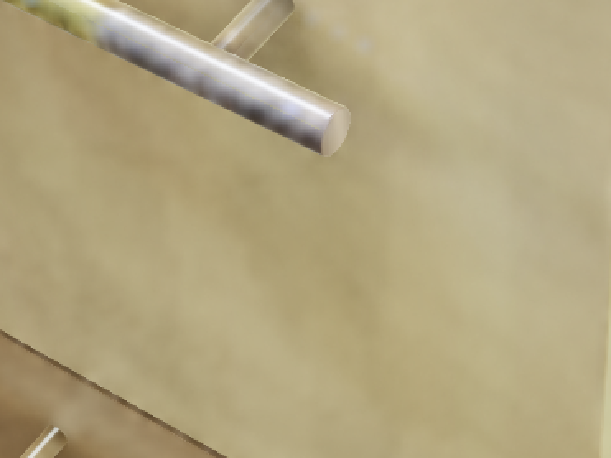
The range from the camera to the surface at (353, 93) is 527 mm.
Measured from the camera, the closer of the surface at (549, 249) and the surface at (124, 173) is the surface at (549, 249).
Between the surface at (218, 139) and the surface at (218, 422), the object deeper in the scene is the surface at (218, 422).
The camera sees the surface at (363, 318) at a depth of 600 mm.
